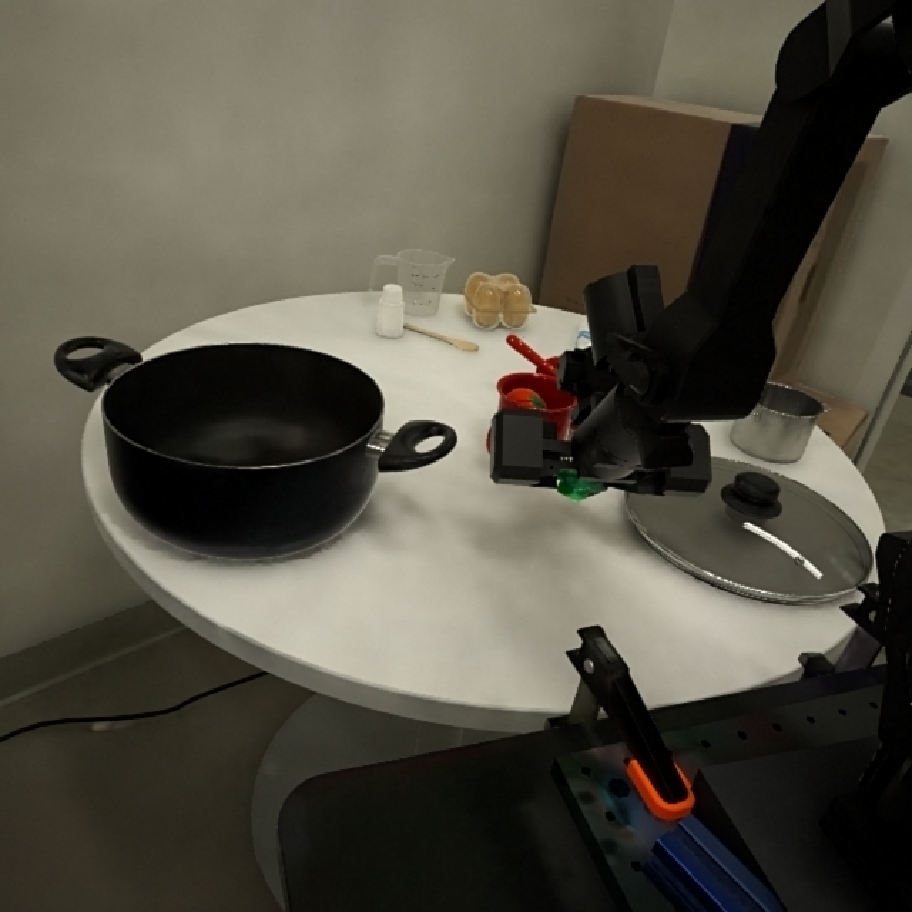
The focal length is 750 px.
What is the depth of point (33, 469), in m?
1.212
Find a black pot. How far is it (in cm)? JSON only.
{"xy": [228, 428], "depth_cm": 79.5}
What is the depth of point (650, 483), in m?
0.651
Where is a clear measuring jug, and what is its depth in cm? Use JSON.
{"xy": [425, 281], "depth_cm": 115.7}
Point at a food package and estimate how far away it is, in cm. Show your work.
Location: (496, 297)
Endpoints: (463, 300), (531, 300)
Size in pixels = 531 - 463 = 68 px
True size ≈ 11.1 cm
Depth = focal length · true size / size in pixels = 750 · 11.1 / 68 = 122.4 cm
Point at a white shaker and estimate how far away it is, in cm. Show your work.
Location: (391, 321)
Endpoints: (388, 338), (394, 300)
Size in pixels = √((394 - 388)² + (338 - 300)²) = 38 px
True size ≈ 5.6 cm
Depth = focal length · true size / size in pixels = 750 · 5.6 / 38 = 110.5 cm
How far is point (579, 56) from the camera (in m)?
1.609
